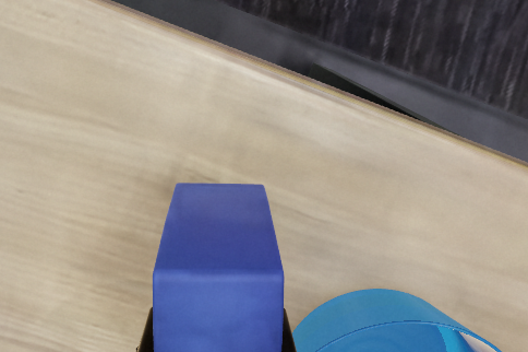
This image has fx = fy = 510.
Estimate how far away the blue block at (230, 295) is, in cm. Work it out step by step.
Real span ≈ 3.6 cm
Edges: (153, 295), (283, 295)
Apparent span = 283 − 153 = 130 px
Depth = focal length × real span / apparent span = 510 × 3.6 / 130 = 14.1 cm
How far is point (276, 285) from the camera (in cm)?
13.8
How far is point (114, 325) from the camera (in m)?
0.27
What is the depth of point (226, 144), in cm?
24.1
